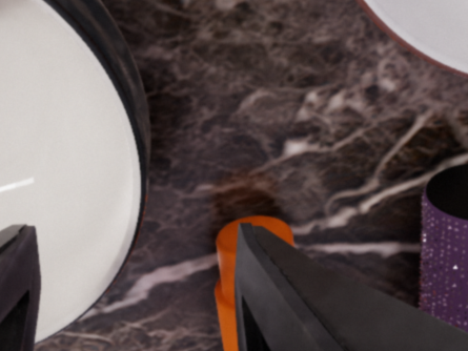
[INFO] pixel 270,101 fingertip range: 90mm
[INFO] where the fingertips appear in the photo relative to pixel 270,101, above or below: Below
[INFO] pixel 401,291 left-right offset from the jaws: Right: 92mm
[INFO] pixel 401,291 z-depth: 250mm
